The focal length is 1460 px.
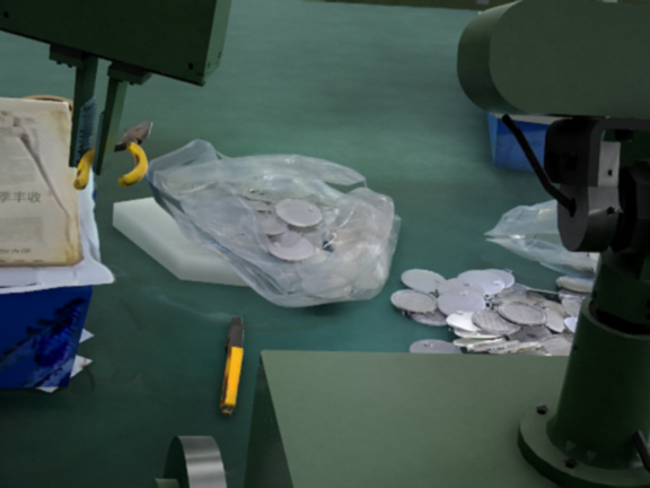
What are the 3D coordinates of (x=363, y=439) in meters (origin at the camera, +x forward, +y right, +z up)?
(0.608, 0.016, -0.082)

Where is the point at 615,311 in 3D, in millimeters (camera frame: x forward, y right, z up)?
(577, 115, -26)

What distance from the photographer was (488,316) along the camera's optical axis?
1.19m

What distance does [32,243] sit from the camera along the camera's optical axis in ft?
3.46

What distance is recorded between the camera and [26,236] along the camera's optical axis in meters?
1.06

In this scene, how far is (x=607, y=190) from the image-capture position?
1.809 ft

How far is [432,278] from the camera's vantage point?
127.8cm

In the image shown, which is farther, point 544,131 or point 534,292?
point 544,131

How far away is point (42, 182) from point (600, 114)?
679mm

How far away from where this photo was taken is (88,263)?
1.04 meters

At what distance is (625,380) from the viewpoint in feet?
1.91

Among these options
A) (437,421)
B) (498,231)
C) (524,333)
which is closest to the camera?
(437,421)

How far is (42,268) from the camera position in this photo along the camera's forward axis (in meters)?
1.03

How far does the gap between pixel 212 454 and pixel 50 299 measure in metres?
0.43

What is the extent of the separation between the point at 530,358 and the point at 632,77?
18.4cm

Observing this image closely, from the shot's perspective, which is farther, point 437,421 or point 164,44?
point 164,44

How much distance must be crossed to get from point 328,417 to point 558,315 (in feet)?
2.07
